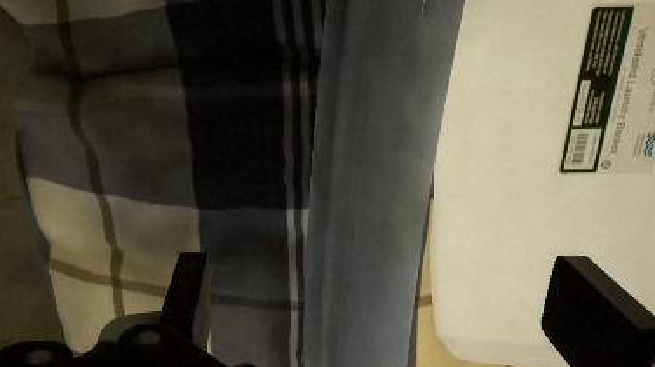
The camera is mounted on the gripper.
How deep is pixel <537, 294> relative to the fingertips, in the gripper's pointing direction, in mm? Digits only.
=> 252
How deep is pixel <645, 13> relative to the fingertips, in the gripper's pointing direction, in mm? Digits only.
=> 252
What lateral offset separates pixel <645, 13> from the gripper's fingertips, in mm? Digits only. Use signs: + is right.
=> +198
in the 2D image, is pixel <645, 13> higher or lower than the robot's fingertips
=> higher
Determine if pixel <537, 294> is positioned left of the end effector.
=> no
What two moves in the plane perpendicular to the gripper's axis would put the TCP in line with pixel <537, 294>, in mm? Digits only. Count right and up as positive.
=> (+173, -145)
